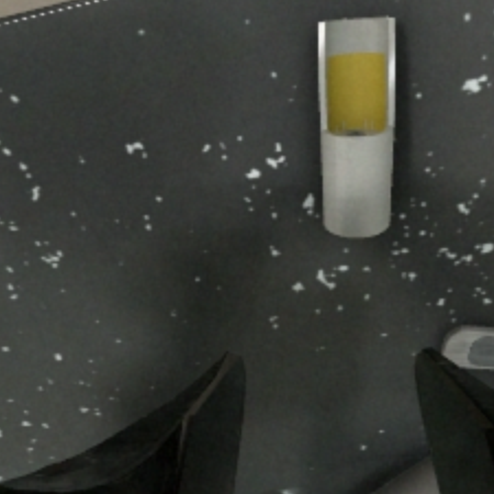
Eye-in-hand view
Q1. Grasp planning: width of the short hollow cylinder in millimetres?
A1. Roughly 21mm.

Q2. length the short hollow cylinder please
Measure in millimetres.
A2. Roughly 61mm.

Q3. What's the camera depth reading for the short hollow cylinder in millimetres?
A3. Roughly 133mm.

